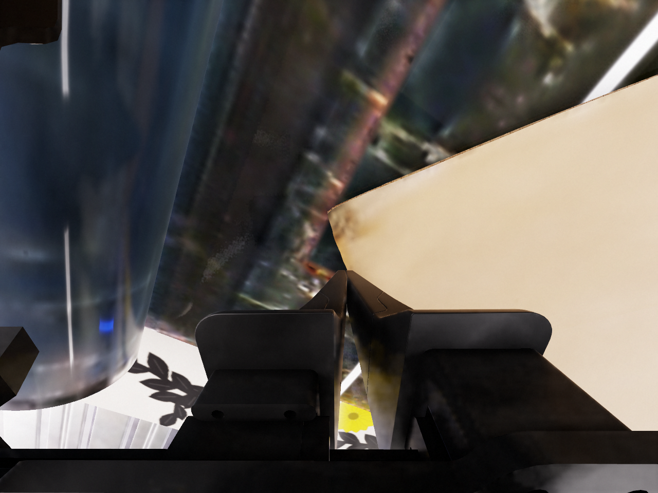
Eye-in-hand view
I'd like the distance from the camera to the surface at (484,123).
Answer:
It's 10.2 cm away.
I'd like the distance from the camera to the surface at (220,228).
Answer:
It's 12.3 cm away.
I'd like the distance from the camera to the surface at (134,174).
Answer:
It's 6.8 cm away.
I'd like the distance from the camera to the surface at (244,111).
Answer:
It's 10.0 cm away.
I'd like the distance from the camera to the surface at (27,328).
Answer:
It's 7.4 cm away.
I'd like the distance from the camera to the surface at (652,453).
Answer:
It's 2.2 cm away.
